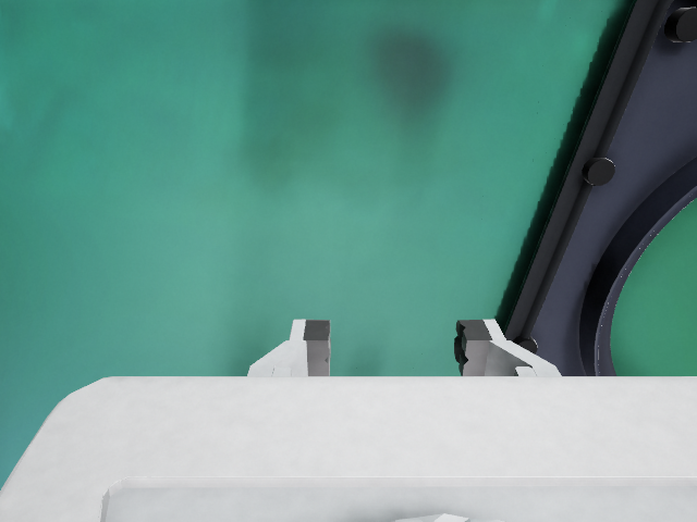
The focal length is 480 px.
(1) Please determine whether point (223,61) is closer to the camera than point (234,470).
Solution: no
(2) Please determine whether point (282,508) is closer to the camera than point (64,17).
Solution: yes
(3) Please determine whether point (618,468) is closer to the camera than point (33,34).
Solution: yes
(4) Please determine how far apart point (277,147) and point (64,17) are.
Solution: 4.1 inches
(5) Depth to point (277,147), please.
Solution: 9.3 inches
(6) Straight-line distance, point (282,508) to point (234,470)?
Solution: 0.6 inches
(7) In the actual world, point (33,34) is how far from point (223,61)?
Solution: 3.3 inches
